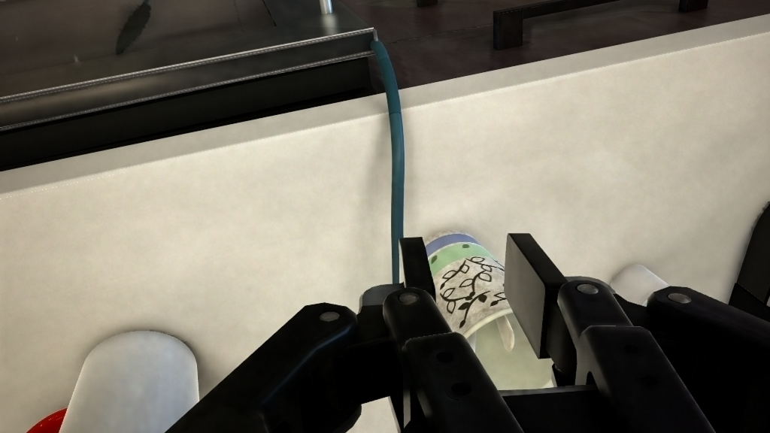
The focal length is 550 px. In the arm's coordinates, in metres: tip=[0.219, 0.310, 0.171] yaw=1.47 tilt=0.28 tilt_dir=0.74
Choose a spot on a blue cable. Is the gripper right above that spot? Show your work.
Blue cable: at (399, 183)
Going straight down, the gripper lands at: (323, 61)
Error right in the image ≈ 0.029 m
Error up in the image ≈ -0.057 m
Image right, in the arm's axes = (cos(yaw), sin(yaw)) = (cos(1.47), sin(1.47)) = (0.101, 0.995)
Image up, in the arm's axes = (-sin(yaw), cos(yaw)) = (-0.995, 0.101)
Move = error right × image right + error up × image up = 0.029 × (0.101, 0.995) + (-0.057) × (-0.995, 0.101) = (0.060, 0.023) m
Goal = tip + move = (0.219, 0.310) + (0.060, 0.023) = (0.279, 0.333) m
Length of the move = √(0.060² + 0.023²) = 0.064 m
Lined up (within 0.02 m)? 0.064 ≥ 0.02, so no
